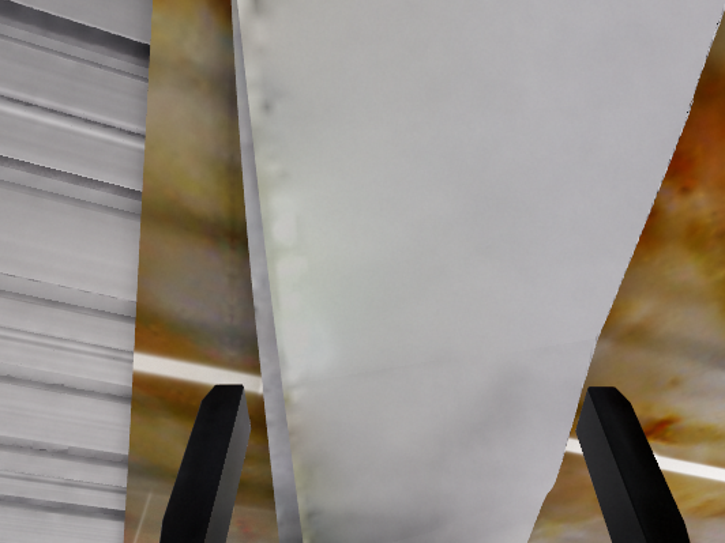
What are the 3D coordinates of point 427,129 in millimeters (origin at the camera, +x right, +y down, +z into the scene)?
(13, -29, 109)

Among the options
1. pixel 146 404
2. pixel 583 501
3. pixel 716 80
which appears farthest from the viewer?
pixel 583 501

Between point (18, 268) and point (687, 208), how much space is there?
200 mm

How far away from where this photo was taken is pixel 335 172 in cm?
11.0

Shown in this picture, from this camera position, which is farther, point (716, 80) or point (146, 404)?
point (146, 404)

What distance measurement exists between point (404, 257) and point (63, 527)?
21.7cm

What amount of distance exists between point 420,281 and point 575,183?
44 mm

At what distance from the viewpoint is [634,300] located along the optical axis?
0.568ft

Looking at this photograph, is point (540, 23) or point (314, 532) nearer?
point (540, 23)

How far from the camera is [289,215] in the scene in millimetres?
114

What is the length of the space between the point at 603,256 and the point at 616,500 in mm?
62

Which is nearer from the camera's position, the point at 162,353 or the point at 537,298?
the point at 537,298

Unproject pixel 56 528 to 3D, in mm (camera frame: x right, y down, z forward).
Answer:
(-137, 115, 241)

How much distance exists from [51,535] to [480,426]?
0.674ft

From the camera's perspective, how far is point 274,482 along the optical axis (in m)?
0.203

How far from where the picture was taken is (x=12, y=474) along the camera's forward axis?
0.722ft

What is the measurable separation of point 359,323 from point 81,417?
0.419ft

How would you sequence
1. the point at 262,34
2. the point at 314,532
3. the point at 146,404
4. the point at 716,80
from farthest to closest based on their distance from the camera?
1. the point at 146,404
2. the point at 314,532
3. the point at 716,80
4. the point at 262,34

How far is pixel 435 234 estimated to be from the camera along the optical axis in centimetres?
12.6

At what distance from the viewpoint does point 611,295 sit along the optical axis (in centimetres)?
15.3

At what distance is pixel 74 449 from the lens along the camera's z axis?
22.1 centimetres

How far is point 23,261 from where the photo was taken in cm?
16.1

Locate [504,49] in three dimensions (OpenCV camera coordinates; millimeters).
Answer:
(28, -44, 103)
